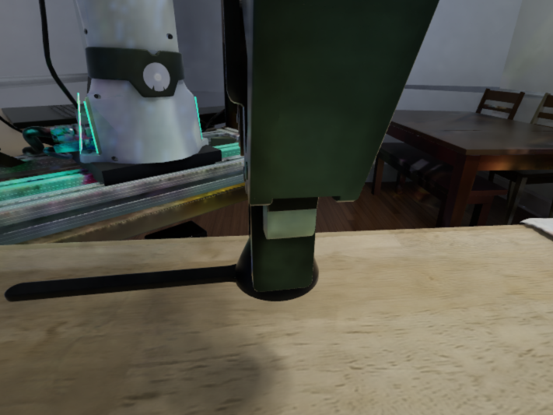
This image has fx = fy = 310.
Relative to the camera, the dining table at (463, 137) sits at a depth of 1548mm.
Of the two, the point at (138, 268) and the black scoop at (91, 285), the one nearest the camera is the black scoop at (91, 285).
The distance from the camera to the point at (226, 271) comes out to 130mm.
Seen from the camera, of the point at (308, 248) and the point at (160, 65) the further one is the point at (160, 65).
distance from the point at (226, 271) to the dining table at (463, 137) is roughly 1797mm
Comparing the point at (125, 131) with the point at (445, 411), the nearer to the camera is the point at (445, 411).
